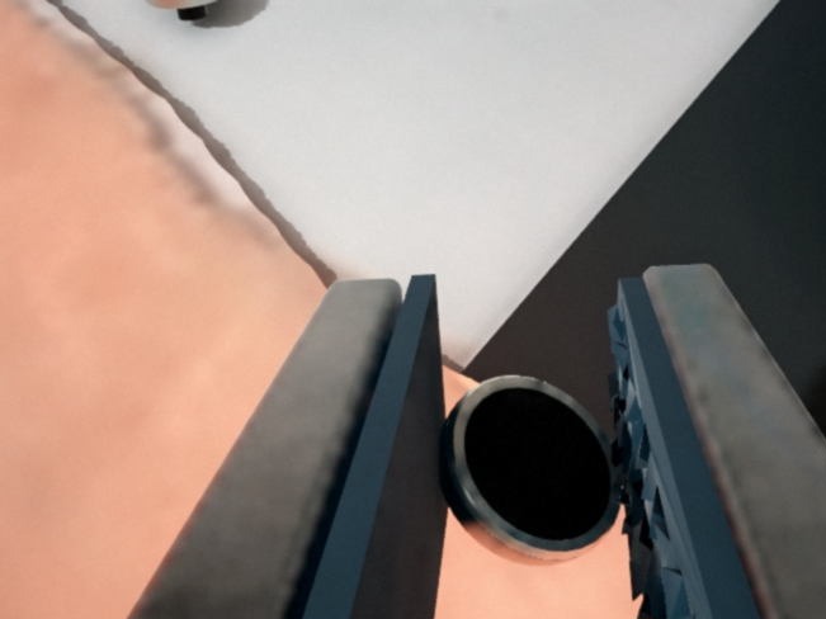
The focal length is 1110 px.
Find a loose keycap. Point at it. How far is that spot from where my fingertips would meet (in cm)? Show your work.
Where the fingertips would meet: pixel (525, 380), depth ≈ 9.6 cm
Loose keycap: pixel (505, 435), depth ≈ 9.1 cm
Forward = object depth - fingertip depth = 9.1 - 9.6 = -0.5 cm
Right of the fingertips ≈ -0.2 cm
Down from the fingertips ≈ 0.4 cm
Total distance = √(forward² + right² + down²) = √((-0.5)² + (-0.2)² + 0.4²) = 0.7 cm
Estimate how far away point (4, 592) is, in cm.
16.4
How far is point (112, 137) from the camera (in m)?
0.19
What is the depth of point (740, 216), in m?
0.17
